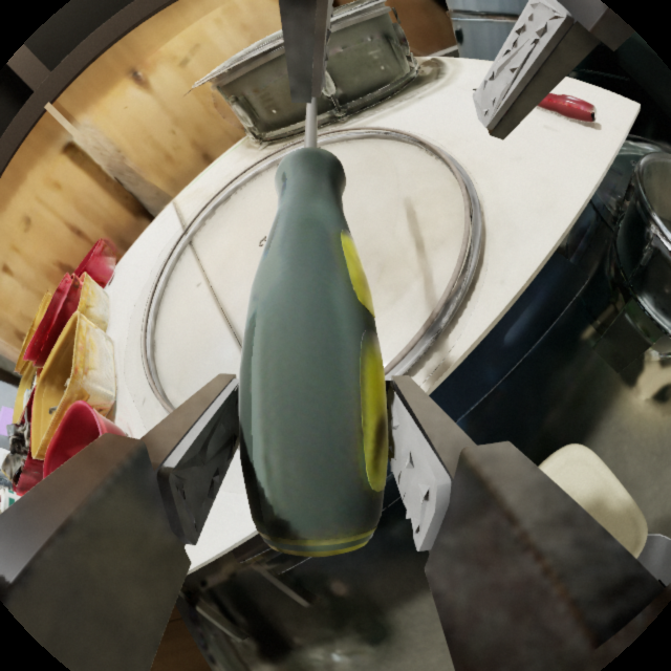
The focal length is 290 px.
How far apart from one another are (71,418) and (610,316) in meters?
1.32

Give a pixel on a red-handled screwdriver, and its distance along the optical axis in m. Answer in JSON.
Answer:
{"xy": [557, 105], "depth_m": 0.205}

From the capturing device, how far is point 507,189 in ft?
0.68

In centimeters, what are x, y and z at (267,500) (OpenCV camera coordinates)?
(-1.2, 2.9, 4.5)

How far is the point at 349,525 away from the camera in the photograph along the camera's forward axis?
0.141 feet

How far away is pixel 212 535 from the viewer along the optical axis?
0.595 ft

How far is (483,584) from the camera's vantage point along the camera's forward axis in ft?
0.06

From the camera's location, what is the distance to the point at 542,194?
0.622ft

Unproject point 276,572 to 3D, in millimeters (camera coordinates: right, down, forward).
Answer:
(-216, 865, 814)

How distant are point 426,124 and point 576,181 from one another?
20.2cm

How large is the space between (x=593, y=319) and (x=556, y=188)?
0.92m

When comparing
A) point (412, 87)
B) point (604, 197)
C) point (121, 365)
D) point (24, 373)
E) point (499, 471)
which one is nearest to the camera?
point (499, 471)

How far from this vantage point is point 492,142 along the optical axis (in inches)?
9.39

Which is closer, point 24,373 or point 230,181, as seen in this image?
point 230,181

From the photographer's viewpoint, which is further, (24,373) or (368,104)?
(24,373)

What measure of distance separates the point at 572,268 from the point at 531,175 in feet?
1.46

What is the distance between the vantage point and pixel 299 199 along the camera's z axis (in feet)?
0.25

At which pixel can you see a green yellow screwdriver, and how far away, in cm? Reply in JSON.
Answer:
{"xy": [333, 339], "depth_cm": 5.4}

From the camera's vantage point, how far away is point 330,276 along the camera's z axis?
0.06 meters
